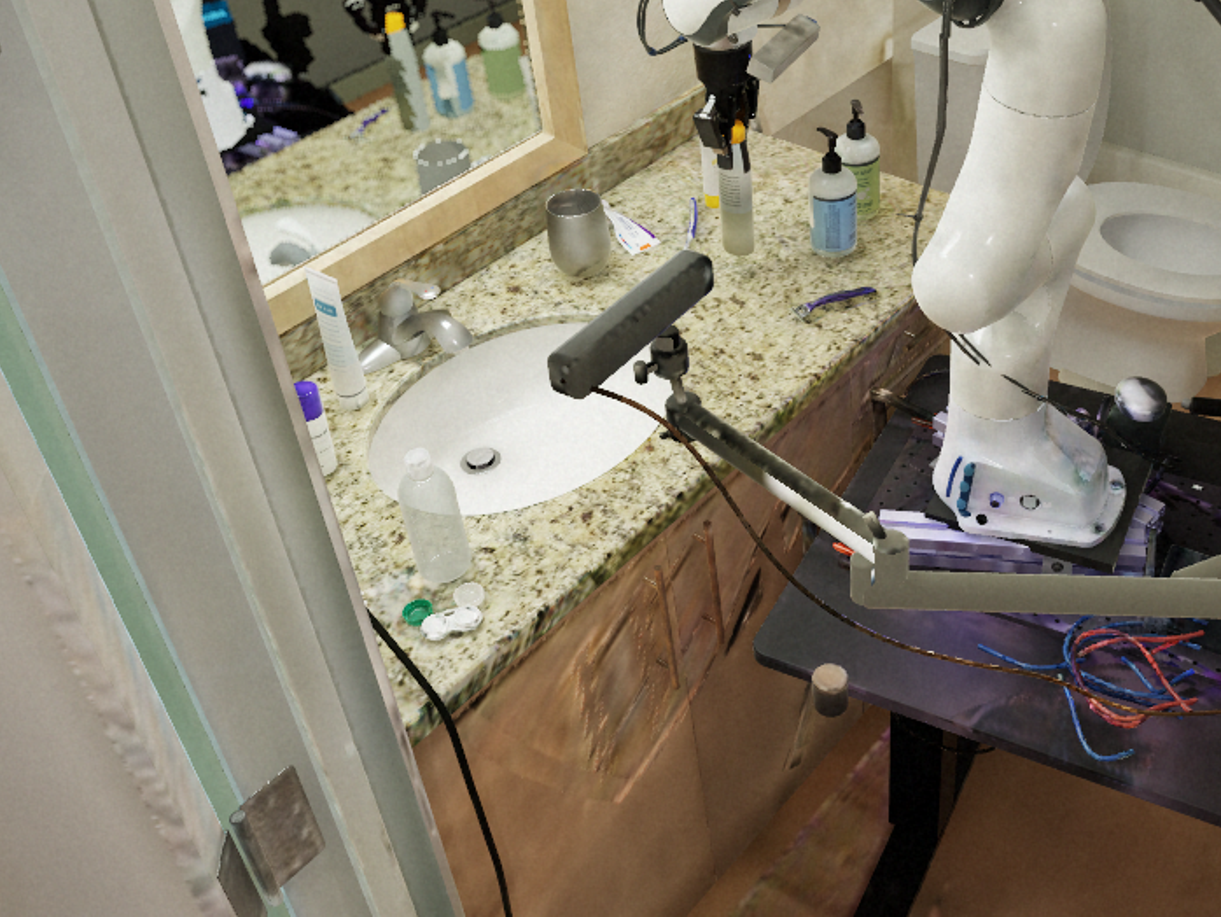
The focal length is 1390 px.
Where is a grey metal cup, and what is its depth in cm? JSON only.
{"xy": [581, 228], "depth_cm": 190.8}
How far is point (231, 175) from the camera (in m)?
1.64
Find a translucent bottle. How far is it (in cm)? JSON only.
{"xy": [431, 517], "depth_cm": 144.0}
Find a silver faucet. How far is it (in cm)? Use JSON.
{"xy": [443, 326], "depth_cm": 175.8}
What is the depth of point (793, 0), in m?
1.61
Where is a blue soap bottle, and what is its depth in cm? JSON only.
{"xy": [840, 195], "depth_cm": 191.4}
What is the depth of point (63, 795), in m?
0.98
